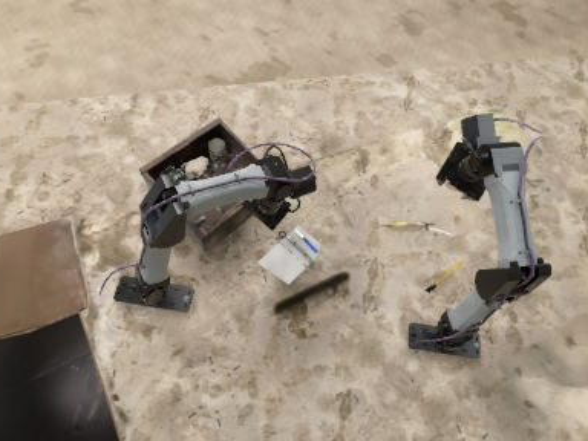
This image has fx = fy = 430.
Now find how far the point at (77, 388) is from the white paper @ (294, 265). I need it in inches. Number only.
24.2
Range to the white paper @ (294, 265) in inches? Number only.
49.0
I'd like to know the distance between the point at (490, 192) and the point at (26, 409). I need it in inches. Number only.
45.2
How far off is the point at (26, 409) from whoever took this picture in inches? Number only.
41.3
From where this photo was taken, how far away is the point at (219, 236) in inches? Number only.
48.7
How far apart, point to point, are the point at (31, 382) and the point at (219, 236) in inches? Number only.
22.2
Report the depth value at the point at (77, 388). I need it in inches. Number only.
42.3
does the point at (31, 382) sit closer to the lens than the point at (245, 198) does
no
